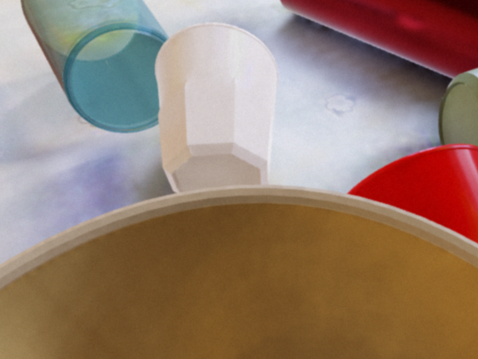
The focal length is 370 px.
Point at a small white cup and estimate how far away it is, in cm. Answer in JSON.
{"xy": [233, 142], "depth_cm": 14.9}
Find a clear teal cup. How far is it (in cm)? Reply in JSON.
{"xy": [87, 20], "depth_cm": 17.6}
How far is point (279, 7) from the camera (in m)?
0.326
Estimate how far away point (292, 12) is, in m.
0.319
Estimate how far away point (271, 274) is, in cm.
5.4
